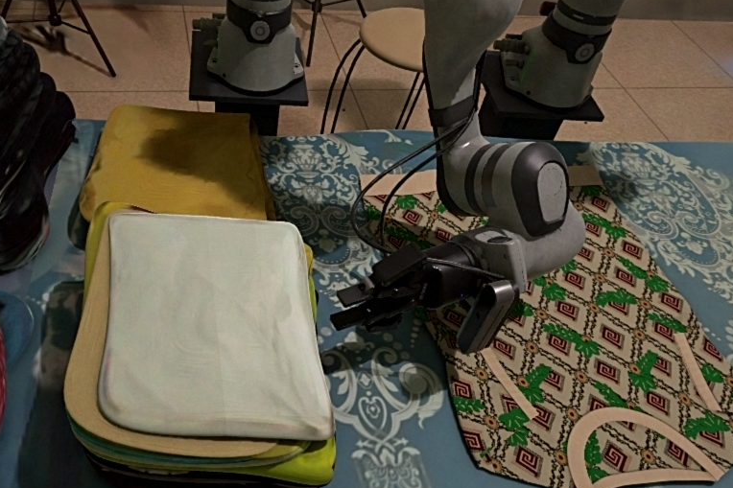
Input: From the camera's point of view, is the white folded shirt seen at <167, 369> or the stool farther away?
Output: The stool is further away.
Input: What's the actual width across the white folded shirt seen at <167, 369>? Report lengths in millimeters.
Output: I'd say 230 mm.
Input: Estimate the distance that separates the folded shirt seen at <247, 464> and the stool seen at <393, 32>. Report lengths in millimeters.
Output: Close to 1057 mm.
